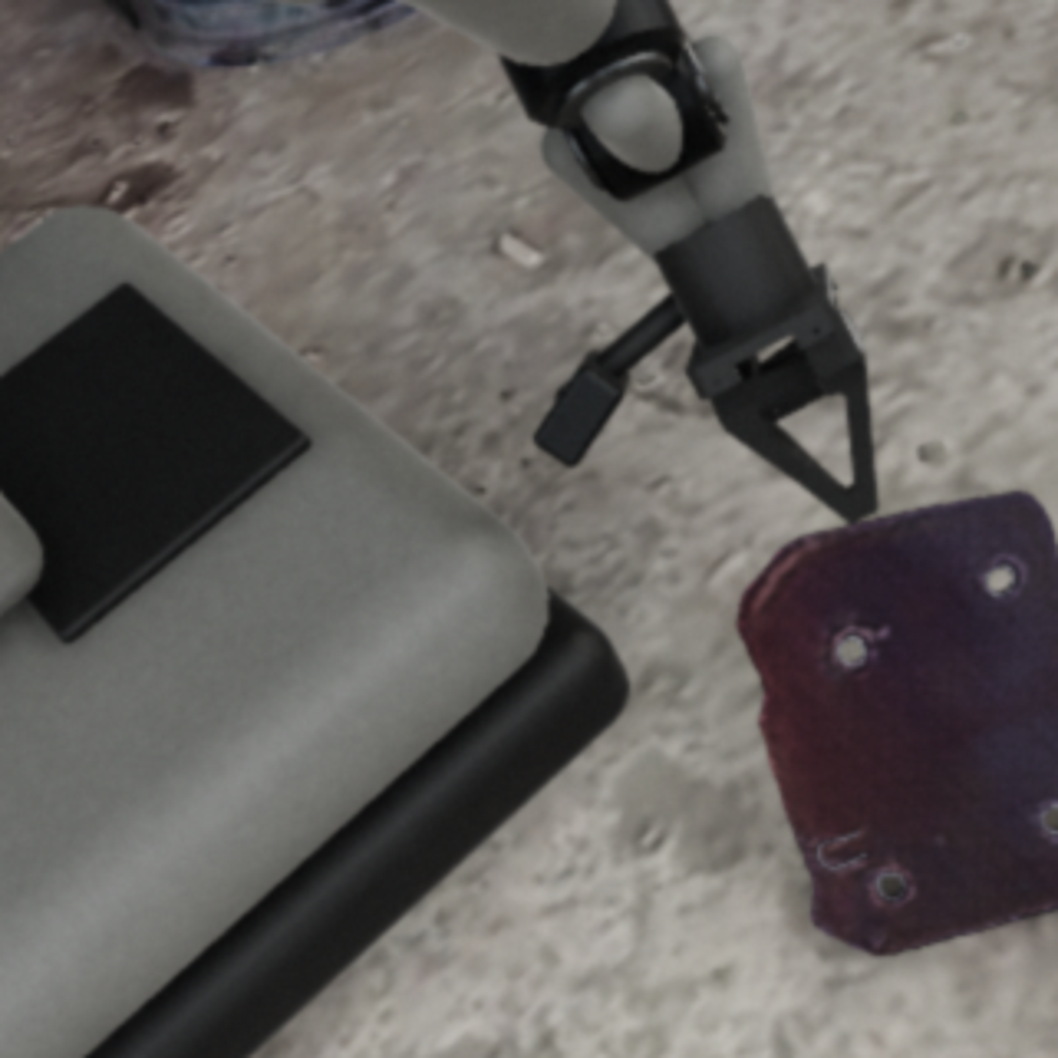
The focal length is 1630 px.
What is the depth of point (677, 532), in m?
0.970
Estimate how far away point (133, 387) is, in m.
0.843
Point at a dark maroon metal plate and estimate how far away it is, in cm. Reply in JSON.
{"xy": [858, 772], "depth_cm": 76.0}
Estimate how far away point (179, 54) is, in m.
1.417
